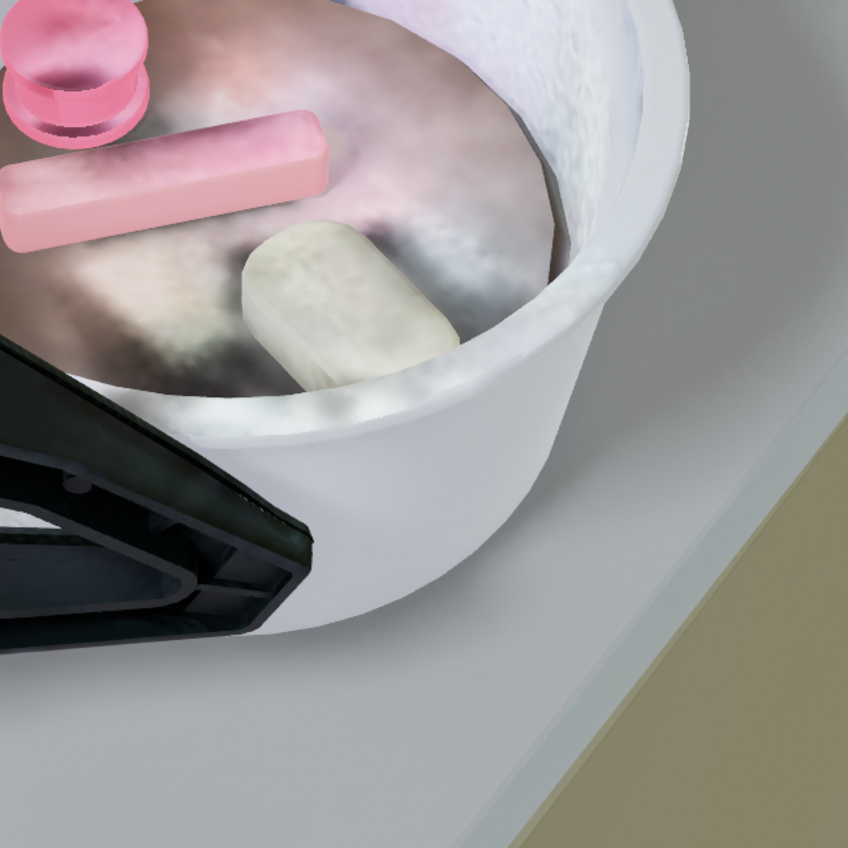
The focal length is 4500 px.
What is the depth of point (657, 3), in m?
0.47
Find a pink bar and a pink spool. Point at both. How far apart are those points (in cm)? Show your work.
Pink bar: pixel (224, 179), depth ≈ 47.8 cm
Pink spool: pixel (78, 96), depth ≈ 48.0 cm
Difference in the image plane ≈ 1.8 cm
Depth difference = 48.0 - 47.8 = 0.2 cm
Total distance = √(difference in the image plane² + depth difference²) = √(1.8² + 0.2²) = 1.8 cm
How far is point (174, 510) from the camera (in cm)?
42.5
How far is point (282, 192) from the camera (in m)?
0.48
